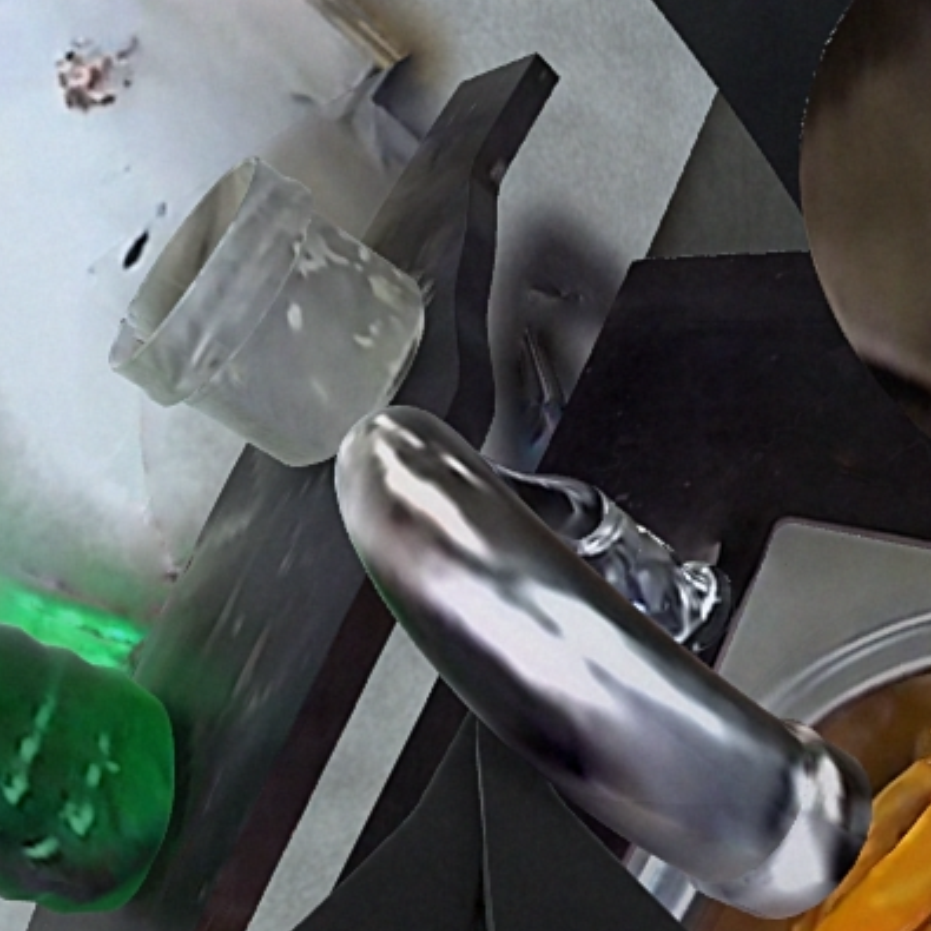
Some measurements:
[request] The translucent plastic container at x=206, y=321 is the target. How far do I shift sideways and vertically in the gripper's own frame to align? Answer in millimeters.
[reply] left: 82 millimeters, up: 29 millimeters
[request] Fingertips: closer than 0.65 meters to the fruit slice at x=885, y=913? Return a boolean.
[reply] true
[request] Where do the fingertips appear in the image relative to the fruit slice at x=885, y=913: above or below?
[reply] above
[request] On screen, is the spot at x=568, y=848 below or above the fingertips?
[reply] below
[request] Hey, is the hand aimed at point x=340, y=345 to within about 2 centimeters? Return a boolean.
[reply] false
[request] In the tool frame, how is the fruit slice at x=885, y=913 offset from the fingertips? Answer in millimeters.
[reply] right: 175 millimeters, down: 219 millimeters, forward: 83 millimeters
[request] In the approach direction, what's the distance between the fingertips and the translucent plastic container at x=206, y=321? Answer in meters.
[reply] 0.122 meters
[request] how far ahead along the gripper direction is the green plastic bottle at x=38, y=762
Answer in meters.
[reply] 0.049 meters
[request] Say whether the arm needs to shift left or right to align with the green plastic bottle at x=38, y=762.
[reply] left
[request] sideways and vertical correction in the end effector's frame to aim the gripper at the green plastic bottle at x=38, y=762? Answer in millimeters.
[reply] left: 132 millimeters, down: 79 millimeters
